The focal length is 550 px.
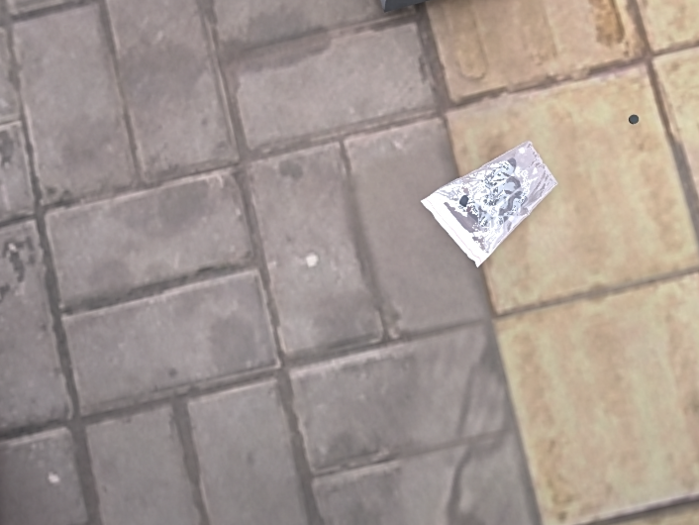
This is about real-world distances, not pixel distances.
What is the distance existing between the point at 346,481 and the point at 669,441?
0.292m

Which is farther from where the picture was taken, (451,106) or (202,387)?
(451,106)

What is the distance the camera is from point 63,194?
0.524 m

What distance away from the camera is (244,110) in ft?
1.757

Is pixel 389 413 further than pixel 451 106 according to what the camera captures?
No

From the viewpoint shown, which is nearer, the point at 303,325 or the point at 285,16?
the point at 303,325

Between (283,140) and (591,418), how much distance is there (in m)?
0.382

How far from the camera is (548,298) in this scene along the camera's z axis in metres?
0.517

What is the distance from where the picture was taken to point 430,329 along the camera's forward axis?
1.681 feet

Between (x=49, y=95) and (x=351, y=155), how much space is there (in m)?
0.303

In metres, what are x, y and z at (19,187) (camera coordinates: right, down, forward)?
(-0.320, -0.072, 0.525)

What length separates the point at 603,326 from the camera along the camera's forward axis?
514mm

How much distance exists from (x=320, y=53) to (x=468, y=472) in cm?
41.6

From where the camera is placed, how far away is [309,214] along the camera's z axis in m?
0.524

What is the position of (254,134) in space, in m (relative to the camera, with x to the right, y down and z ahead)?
(-0.091, -0.122, 0.533)

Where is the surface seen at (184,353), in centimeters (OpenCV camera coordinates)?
(-15.5, 8.5, 50.7)

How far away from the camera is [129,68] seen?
0.540m

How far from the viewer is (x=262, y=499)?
19.38 inches

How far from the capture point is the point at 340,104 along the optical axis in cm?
53.7

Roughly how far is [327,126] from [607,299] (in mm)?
305

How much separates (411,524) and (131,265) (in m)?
0.352
